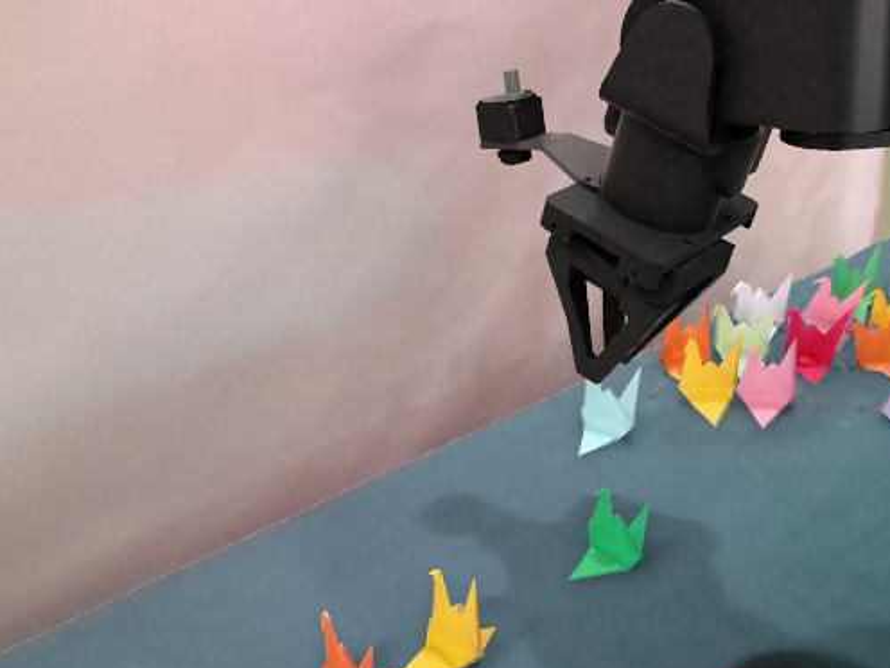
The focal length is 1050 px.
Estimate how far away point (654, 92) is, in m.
0.435
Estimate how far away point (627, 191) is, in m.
0.472
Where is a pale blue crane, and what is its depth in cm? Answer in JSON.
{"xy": [614, 412], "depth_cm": 63.8}
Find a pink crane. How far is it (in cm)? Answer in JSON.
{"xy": [772, 379], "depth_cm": 67.1}
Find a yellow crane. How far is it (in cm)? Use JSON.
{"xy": [456, 650], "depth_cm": 46.8}
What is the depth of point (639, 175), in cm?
46.4
